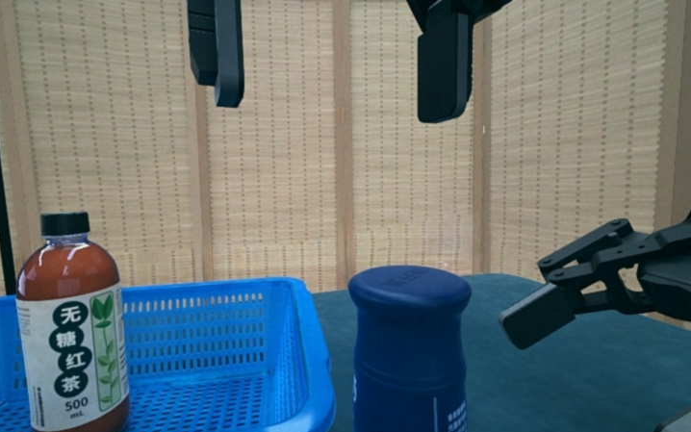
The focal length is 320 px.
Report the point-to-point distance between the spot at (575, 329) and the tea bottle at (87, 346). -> approx. 23.1 in
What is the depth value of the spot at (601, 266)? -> approx. 6.8 in
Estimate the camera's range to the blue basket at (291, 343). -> approx. 10.5 in
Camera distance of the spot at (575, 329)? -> approx. 18.7 in
